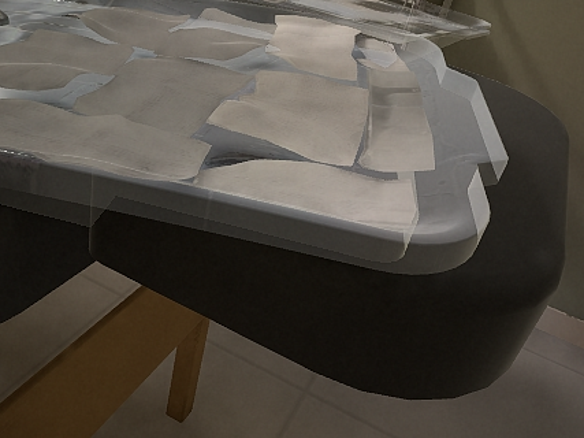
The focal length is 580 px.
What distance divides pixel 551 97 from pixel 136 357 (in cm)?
114.6

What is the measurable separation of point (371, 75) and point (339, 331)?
188mm

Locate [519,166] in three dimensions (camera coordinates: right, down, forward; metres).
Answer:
(0.143, -0.033, 0.372)

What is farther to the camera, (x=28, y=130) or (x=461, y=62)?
(x=461, y=62)

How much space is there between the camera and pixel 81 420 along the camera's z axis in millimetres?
684

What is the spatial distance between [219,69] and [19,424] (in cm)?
42.5

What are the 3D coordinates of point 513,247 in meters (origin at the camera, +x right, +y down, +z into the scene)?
(0.106, 0.013, 0.282)

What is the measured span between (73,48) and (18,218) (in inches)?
4.88

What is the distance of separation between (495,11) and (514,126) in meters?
1.071

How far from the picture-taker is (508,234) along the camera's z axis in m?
0.292

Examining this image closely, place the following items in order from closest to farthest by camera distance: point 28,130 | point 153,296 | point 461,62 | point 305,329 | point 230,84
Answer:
point 28,130 → point 305,329 → point 230,84 → point 153,296 → point 461,62

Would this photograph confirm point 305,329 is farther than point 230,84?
No

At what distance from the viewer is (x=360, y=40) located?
0.436 meters

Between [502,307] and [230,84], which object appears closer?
[502,307]

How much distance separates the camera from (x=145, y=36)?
1.236ft

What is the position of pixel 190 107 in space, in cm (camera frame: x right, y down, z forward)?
(-5.1, -5.6, 29.1)

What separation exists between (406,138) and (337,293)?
9.0 centimetres

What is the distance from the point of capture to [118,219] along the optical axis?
0.942 ft

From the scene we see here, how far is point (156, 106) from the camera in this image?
28.9cm

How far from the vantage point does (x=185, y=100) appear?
29.5cm

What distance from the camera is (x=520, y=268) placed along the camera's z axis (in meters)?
0.267

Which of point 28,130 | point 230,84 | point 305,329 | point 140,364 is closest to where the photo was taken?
point 28,130

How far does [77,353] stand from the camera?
2.005 feet
